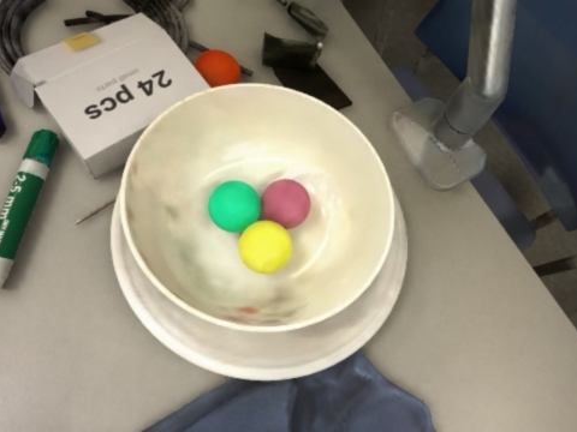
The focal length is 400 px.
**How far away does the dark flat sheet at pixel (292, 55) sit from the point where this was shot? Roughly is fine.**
15 in

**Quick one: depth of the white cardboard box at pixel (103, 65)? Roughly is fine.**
13 in

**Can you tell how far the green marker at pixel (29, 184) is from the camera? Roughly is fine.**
12 in

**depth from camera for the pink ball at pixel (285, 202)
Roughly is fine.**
12 in

